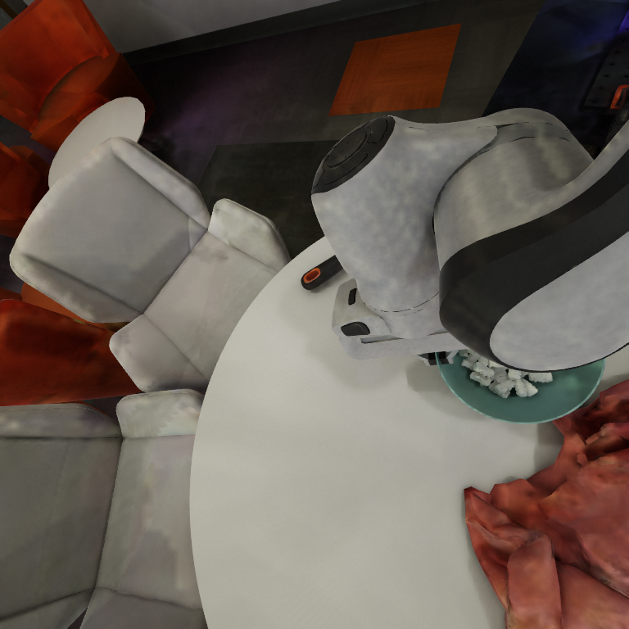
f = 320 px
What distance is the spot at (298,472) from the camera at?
509 mm
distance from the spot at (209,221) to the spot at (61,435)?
819 mm
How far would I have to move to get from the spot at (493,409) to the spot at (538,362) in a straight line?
270 mm
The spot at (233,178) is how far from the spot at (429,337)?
1954 mm
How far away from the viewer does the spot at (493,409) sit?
391 mm
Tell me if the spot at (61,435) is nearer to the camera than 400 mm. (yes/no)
No
